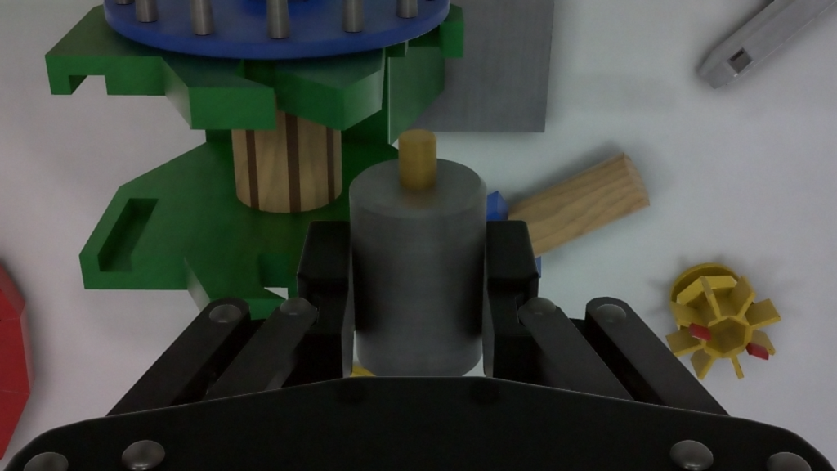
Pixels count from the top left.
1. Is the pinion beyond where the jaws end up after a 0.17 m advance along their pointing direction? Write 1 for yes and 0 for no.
0
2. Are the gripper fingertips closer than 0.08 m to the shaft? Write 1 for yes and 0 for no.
0
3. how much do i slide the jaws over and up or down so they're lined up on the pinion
right: 0.098 m; down: 0.089 m
